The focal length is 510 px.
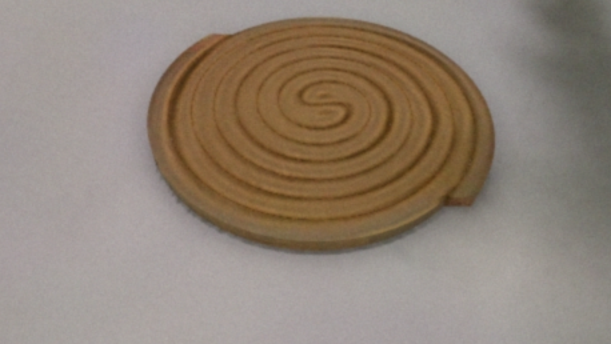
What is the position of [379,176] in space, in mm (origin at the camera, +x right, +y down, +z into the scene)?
(23, 1, 157)

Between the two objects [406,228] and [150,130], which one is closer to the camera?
[406,228]

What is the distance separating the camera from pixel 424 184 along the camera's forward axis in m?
0.15

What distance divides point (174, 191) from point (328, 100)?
0.203ft

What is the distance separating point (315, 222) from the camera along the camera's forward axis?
14.6 cm

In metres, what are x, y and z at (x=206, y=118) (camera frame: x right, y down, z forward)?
(-0.033, -0.018, 0.175)

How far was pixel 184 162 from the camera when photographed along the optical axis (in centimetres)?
16.1

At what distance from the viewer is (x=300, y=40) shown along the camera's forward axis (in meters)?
0.21

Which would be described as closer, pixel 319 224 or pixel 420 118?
pixel 319 224

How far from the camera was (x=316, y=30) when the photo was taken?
0.21 m

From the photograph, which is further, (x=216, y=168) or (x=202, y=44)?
(x=202, y=44)

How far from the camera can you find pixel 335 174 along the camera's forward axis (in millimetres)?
158

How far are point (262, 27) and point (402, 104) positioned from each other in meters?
0.07

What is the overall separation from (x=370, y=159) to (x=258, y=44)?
0.244ft

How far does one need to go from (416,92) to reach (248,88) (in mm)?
62

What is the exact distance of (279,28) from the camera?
0.21 m

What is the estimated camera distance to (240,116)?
17.5cm
